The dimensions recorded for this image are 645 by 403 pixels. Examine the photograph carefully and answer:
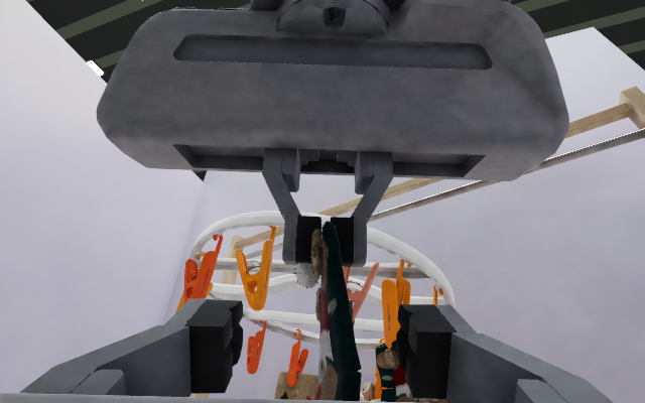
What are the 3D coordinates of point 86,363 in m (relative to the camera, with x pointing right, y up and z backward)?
(-0.044, -0.030, -0.055)

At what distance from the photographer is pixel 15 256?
47.1 cm

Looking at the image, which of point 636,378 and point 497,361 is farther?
point 636,378

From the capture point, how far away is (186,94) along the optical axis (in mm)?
126

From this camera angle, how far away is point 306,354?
502 millimetres

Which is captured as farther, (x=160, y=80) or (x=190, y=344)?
(x=160, y=80)

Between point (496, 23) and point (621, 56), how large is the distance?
1.005 m

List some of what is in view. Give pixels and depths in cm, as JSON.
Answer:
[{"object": "wooden stand", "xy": [633, 104], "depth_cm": 29.7}, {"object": "white oval hanger", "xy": [255, 295], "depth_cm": 24.0}]

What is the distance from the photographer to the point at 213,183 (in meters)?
0.975

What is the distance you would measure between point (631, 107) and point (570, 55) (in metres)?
0.730

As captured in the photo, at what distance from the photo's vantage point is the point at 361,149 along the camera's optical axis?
0.124 m

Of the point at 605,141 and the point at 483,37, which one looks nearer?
the point at 483,37

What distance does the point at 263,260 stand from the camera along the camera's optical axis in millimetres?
254

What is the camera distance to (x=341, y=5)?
127mm

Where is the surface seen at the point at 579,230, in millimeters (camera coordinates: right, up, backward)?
(487, -54, -558)

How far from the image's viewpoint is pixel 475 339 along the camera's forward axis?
68mm

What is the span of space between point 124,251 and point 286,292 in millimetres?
371

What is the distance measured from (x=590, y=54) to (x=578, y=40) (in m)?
0.079
